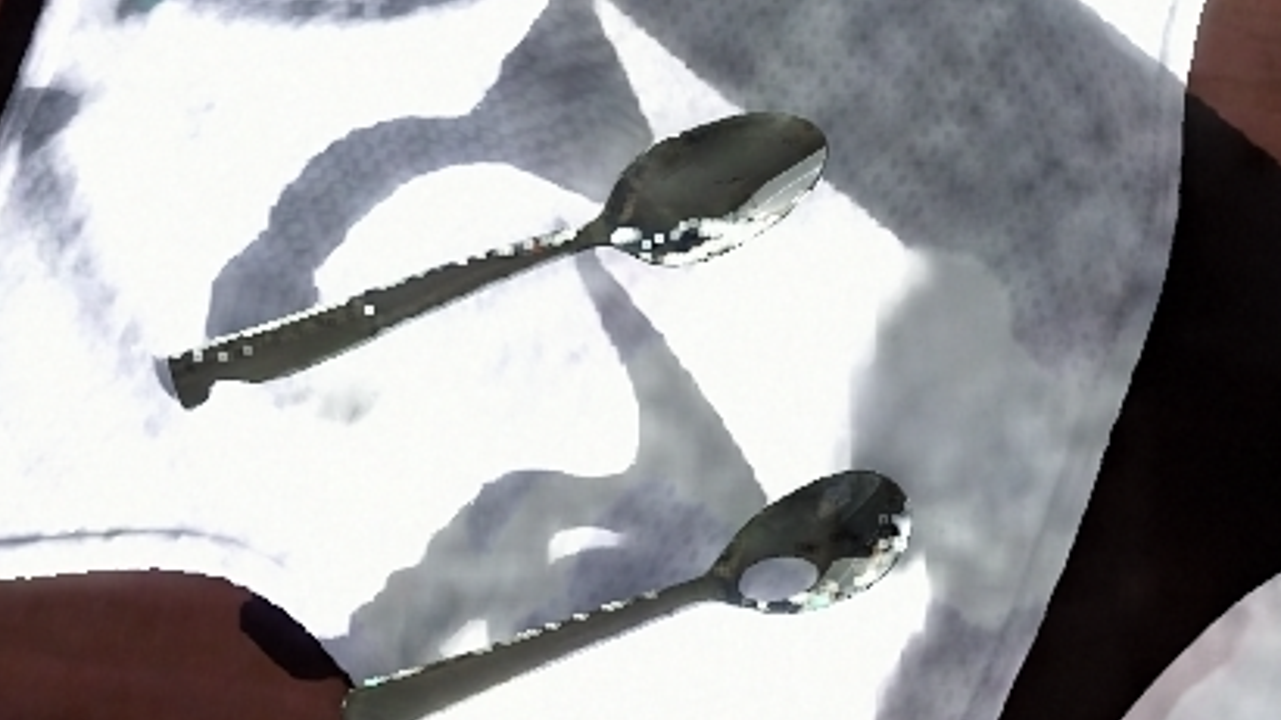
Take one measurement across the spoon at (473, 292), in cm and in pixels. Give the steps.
Real span ≈ 13.9 cm
Edge pixels: (273, 380), (825, 139)
Apparent span = √((825 - 273)² + (380 - 139)²) = 602 px
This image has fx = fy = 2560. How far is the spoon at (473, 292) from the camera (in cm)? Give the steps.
Depth = focal length · real span / apparent span = 2560 · 13.9 / 602 = 59.1 cm
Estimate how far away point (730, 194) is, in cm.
59.9
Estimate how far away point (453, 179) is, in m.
0.61
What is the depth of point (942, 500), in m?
0.58
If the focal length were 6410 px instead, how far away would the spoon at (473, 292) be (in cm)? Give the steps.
Depth = focal length · real span / apparent span = 6410 · 13.9 / 602 = 148.0 cm
